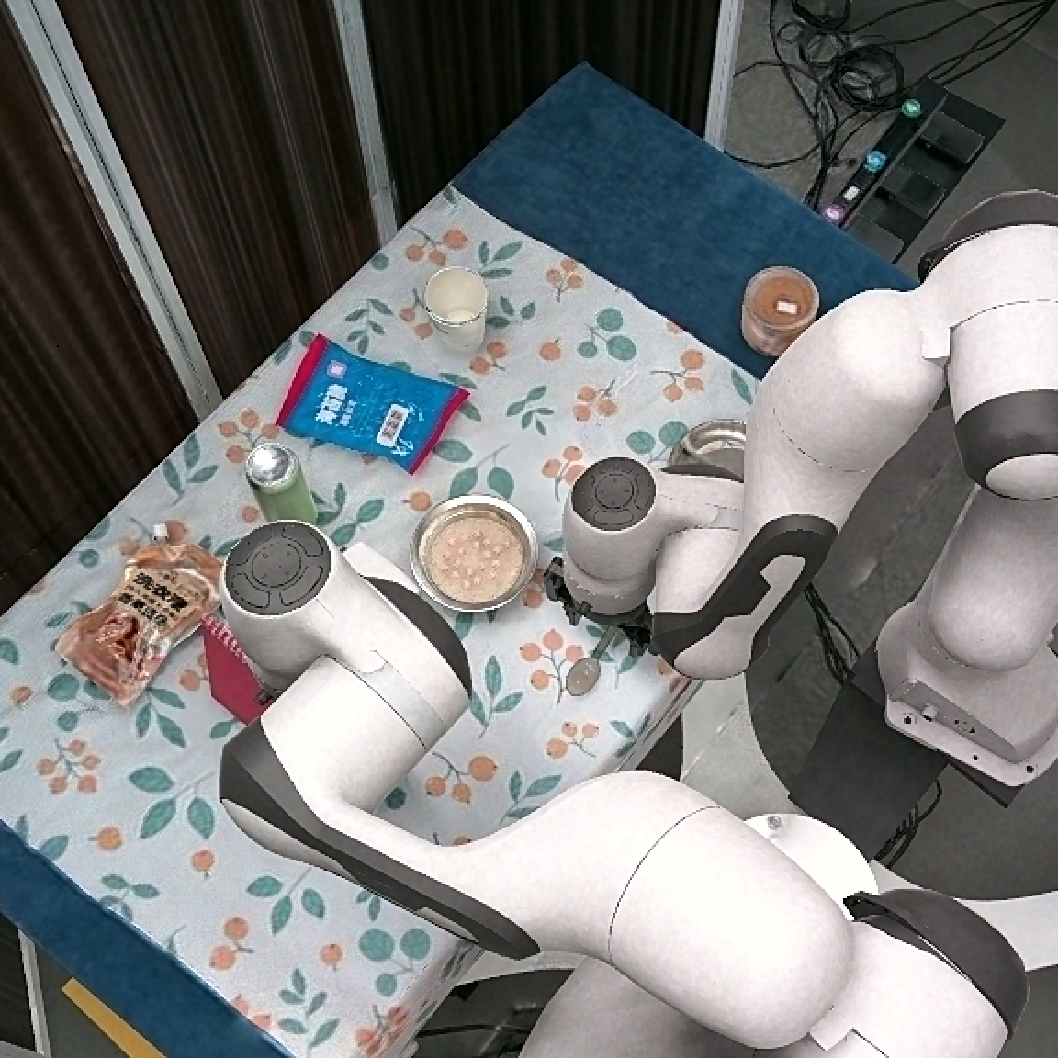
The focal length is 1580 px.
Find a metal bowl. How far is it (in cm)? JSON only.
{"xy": [476, 509], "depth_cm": 170.0}
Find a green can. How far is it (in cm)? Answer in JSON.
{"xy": [285, 478], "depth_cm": 158.9}
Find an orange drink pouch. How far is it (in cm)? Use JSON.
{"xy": [188, 572], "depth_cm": 165.5}
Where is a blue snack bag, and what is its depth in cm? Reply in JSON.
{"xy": [333, 414], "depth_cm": 173.8}
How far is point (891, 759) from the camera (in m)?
1.79
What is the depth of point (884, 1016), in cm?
86.2
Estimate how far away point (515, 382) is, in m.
1.79
